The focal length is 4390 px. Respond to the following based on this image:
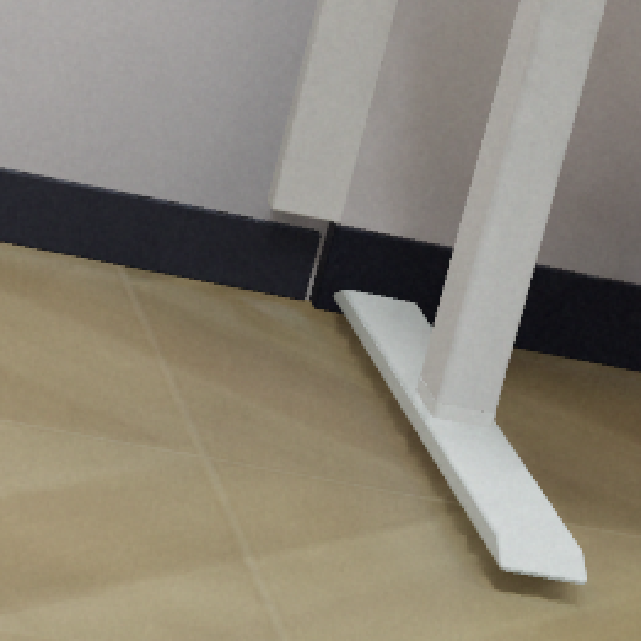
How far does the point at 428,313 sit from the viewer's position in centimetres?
340.1

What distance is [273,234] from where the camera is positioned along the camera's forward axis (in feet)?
11.08

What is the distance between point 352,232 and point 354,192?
0.03 metres

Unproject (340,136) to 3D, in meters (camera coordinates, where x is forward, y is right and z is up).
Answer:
(3.348, 0.015, 0.140)

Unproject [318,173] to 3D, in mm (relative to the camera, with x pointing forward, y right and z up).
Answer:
(3354, -2, 112)

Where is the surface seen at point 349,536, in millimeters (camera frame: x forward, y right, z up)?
(2855, 19, -140)

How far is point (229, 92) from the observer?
3347 mm

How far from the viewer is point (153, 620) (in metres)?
2.60

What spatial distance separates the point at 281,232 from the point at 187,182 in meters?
0.08

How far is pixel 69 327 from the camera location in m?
3.17

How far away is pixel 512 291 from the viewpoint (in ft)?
9.99

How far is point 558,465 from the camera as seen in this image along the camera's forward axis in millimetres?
3136

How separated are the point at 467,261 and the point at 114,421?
27.7cm

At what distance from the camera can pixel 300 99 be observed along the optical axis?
10.941ft

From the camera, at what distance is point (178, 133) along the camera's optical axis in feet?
10.99
